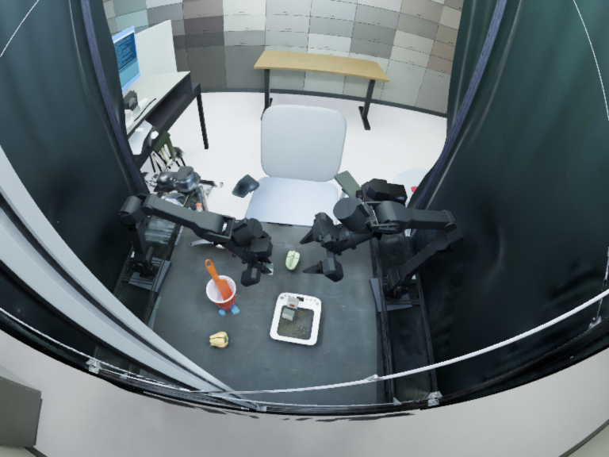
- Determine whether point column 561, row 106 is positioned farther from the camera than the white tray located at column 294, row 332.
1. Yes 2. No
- 2. No
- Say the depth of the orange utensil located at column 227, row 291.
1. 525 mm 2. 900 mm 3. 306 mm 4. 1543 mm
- 2. 900 mm
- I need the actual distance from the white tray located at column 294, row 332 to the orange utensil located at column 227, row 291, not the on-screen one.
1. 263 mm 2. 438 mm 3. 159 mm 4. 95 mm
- 1. 263 mm
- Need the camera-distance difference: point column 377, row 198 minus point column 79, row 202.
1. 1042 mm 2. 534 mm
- 2. 534 mm
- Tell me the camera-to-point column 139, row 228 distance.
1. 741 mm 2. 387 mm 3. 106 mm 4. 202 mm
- 1. 741 mm
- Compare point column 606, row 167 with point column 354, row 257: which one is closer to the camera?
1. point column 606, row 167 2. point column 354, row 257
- 1. point column 606, row 167
